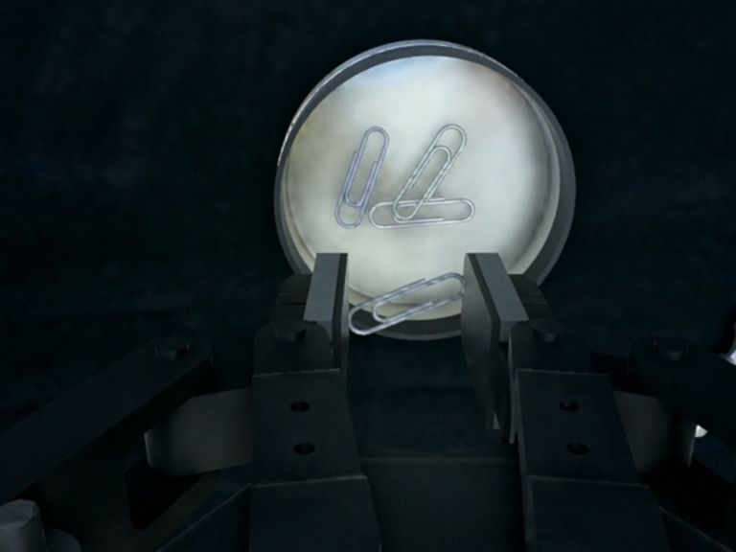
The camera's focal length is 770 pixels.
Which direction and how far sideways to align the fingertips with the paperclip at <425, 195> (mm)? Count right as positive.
+7

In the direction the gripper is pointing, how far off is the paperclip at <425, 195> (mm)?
42

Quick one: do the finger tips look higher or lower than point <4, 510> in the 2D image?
higher

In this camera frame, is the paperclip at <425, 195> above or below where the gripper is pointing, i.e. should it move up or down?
up

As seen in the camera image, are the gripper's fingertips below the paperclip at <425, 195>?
yes

